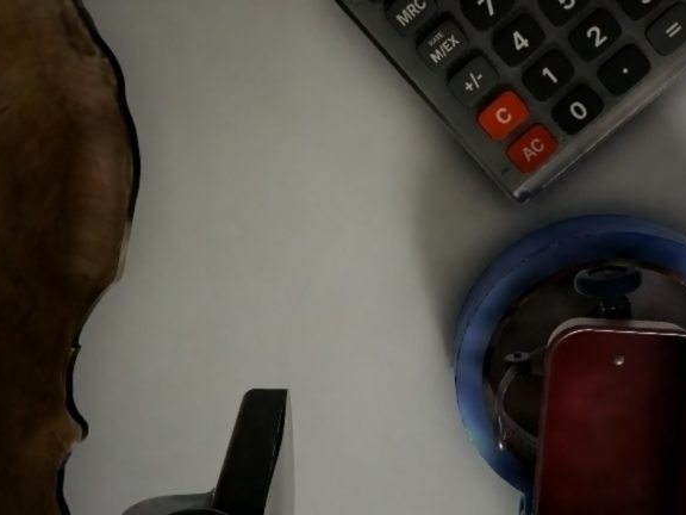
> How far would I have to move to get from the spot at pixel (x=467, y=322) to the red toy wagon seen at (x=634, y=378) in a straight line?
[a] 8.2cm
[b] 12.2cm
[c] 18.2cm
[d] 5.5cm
d
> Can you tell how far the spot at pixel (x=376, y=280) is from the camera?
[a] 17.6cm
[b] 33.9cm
b
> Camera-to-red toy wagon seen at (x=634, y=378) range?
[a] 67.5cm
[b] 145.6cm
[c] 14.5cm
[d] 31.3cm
d
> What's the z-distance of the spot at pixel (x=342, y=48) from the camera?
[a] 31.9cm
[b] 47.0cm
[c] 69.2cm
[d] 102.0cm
a
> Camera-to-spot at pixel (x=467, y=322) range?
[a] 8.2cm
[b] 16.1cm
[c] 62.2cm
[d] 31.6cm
d
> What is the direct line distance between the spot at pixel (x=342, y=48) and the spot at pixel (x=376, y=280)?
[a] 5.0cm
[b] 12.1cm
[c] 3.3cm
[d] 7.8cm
d
